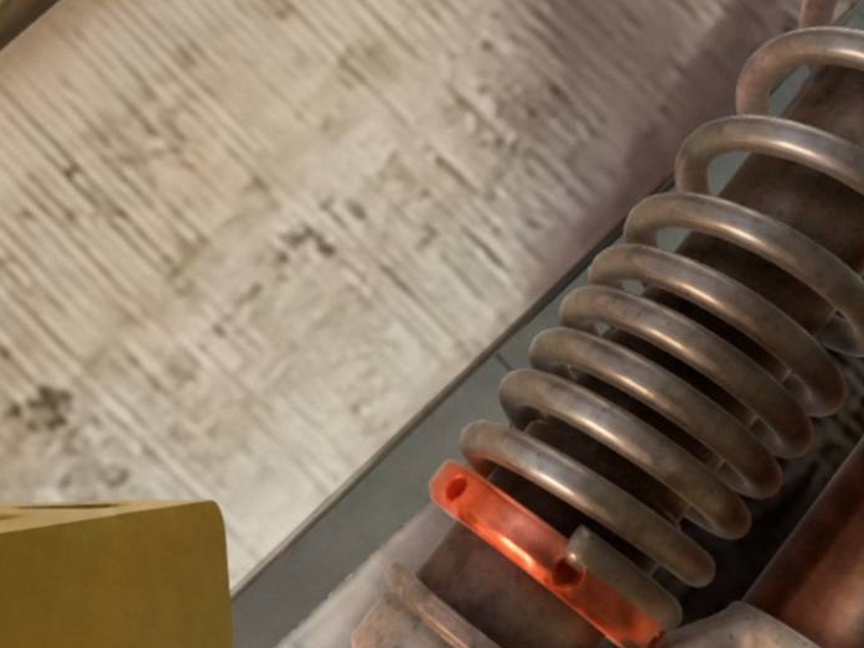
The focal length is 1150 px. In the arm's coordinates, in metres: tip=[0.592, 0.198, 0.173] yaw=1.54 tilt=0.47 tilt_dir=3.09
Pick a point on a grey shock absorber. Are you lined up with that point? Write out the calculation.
Grey shock absorber: pixel (750, 302)
Spot straight below the gripper: (554, 563)
Error right in the image ≈ 0.037 m
Error up in the image ≈ 0.048 m
Image right, in the arm's axes = (cos(yaw), sin(yaw)) = (cos(1.54), sin(1.54)) = (0.031, 1.000)
Image up, in the arm's axes = (-sin(yaw), cos(yaw)) = (-1.000, 0.031)
Move = error right × image right + error up × image up = 0.037 × (0.031, 1.000) + 0.048 × (-1.000, 0.031) = (-0.047, 0.038) m
Target = tip + move = (0.592, 0.198) + (-0.047, 0.038) = (0.545, 0.236) m
Distance to move = √((-0.047)² + 0.038²) = 0.060 m
Lined up (within 0.02 m)? 0.060 ≥ 0.02, so no
